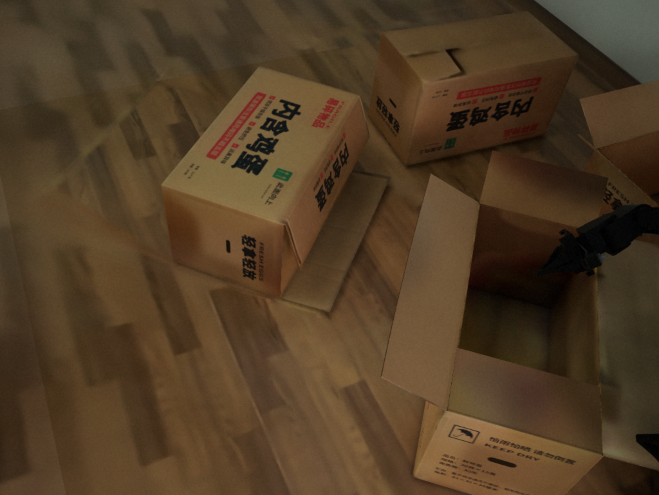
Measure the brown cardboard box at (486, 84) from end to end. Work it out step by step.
Physical span ≈ 70.7 cm
Opposite edges: (370, 102), (571, 72)
Span in the image = √((571 − 370)² + (102 − 72)²) = 203 px
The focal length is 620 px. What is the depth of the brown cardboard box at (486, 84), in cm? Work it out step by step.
Distance from the camera = focal length × physical span ÷ span in the image = 620 × 70.7 ÷ 203 = 215.9 cm
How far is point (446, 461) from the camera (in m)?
1.345
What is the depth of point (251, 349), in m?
1.637
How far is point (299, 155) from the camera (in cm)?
170.7
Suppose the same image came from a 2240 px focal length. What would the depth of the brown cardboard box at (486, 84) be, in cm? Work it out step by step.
Distance from the camera = focal length × physical span ÷ span in the image = 2240 × 70.7 ÷ 203 = 780.1 cm
